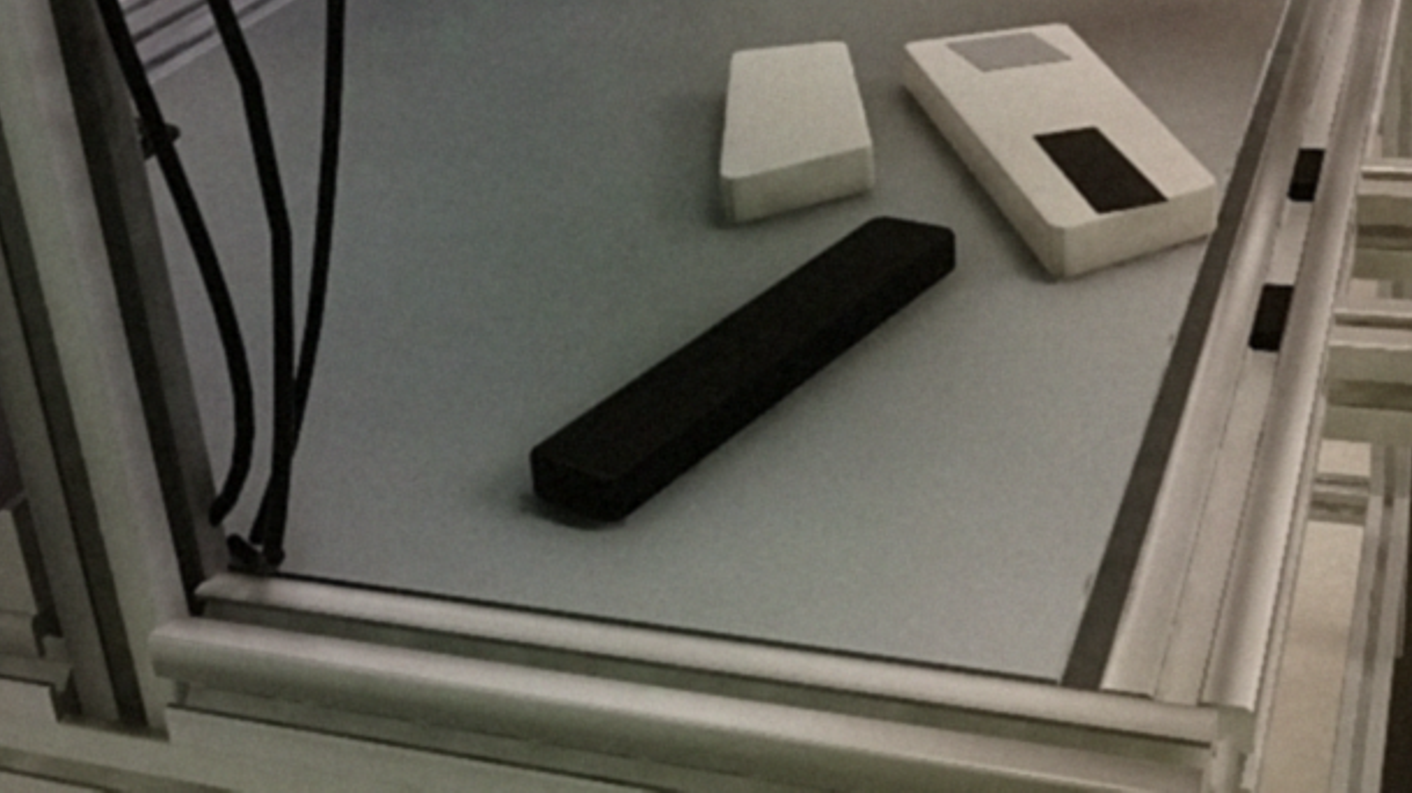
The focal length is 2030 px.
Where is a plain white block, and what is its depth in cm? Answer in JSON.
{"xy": [824, 144], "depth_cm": 64.0}
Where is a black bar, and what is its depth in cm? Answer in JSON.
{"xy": [733, 365], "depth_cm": 51.6}
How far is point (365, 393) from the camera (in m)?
0.55
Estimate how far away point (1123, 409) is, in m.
0.50
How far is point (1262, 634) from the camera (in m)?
0.41
